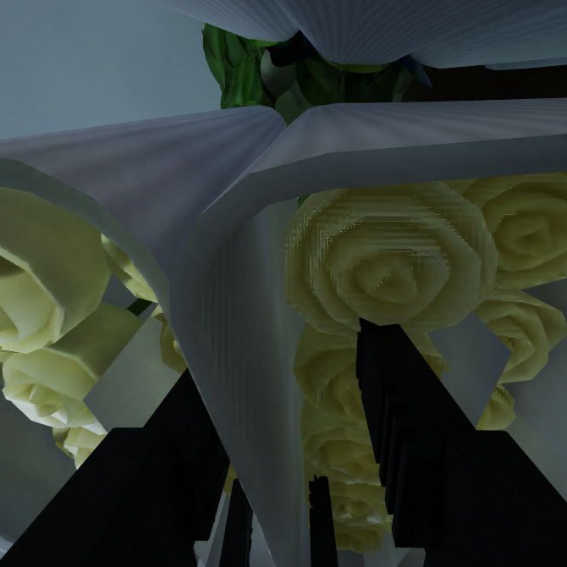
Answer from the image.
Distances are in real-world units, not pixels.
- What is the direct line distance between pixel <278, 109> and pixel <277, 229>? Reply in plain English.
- In the real scene, pixel <278, 109> and pixel <277, 229> are separated by 205 mm, point to point.
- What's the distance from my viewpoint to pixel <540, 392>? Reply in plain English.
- The distance from the camera to pixel <540, 392> comes out to 94 mm.
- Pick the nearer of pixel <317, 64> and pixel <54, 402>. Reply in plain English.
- Of pixel <317, 64> and pixel <54, 402>, the one in front from the camera's view is pixel <54, 402>.
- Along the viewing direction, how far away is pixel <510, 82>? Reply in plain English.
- Pixel <510, 82> is at a depth of 230 mm.
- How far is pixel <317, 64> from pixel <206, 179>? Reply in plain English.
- The distance of pixel <317, 64> from pixel <206, 179> is about 229 mm.
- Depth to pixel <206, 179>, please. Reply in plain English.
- The distance from the camera to pixel <206, 179> is 41 mm.
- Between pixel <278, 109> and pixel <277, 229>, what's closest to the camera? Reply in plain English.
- Between pixel <278, 109> and pixel <277, 229>, the one closer to the camera is pixel <277, 229>.
